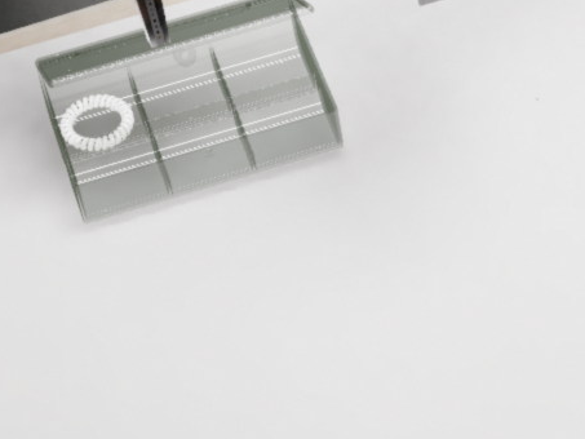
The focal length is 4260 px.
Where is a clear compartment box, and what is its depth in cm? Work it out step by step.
Pixel: (257, 94)
Edge pixels: (169, 20), (217, 185)
Apparent size = √((217 − 169)² + (185 − 20)²) = 172 px
Actual size ≈ 12.1 cm
Depth = focal length × actual size / apparent size = 4260 × 12.1 / 172 = 299.7 cm
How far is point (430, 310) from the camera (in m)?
2.757
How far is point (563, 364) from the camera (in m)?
2.711
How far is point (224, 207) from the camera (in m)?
2.846
